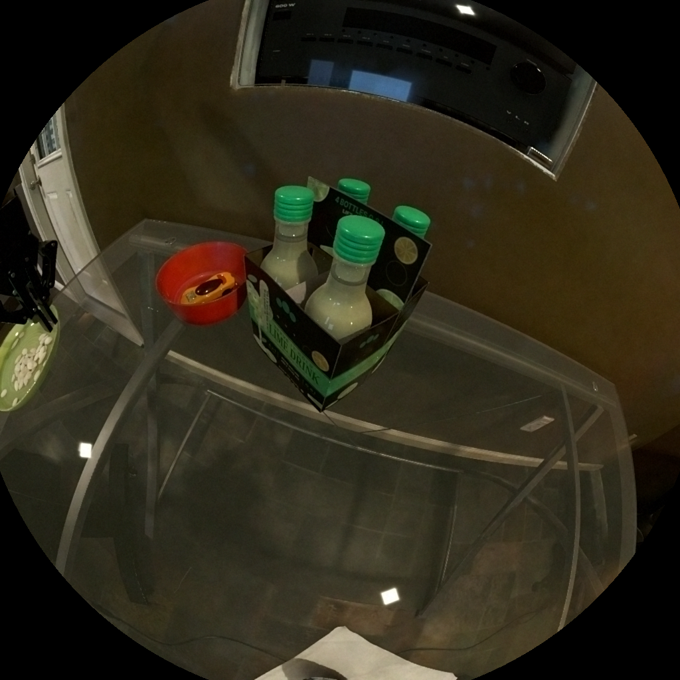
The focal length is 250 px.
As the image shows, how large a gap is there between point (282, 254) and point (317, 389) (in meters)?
0.109

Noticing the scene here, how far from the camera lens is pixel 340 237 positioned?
0.121 metres

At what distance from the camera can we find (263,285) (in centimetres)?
18.1

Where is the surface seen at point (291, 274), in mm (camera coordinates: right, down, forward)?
(-34, -47, 173)

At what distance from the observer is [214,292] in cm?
27.0

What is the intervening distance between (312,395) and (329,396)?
0.063 ft

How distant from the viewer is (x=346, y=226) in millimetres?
117

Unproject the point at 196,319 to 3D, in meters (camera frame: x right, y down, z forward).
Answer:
(-0.155, -0.023, 0.241)

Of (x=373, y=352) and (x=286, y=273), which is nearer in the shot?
(x=286, y=273)

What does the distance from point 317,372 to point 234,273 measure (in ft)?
0.695

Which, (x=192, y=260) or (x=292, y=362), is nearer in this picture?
(x=292, y=362)

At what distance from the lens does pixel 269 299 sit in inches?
7.34

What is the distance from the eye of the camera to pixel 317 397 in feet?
0.698

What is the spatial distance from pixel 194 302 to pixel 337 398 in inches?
7.68

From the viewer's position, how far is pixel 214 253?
0.963 feet

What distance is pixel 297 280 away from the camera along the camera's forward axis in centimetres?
17.6

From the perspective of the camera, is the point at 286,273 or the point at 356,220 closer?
the point at 356,220
